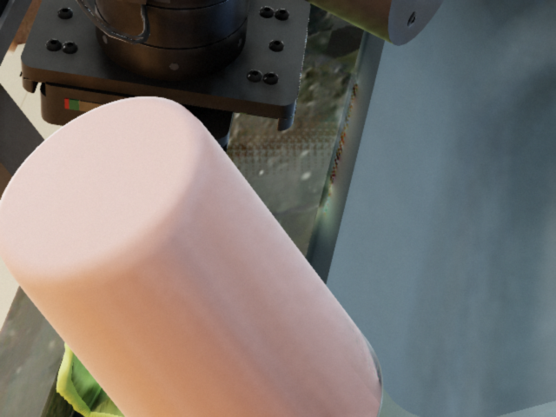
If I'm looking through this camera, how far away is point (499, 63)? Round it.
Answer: Its depth is about 32 inches.
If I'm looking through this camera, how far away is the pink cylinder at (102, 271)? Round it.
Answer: Its depth is about 13 inches.
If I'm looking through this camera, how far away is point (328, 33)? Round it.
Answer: Its depth is about 28 inches.
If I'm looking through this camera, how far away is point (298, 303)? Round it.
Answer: Its depth is about 15 inches.
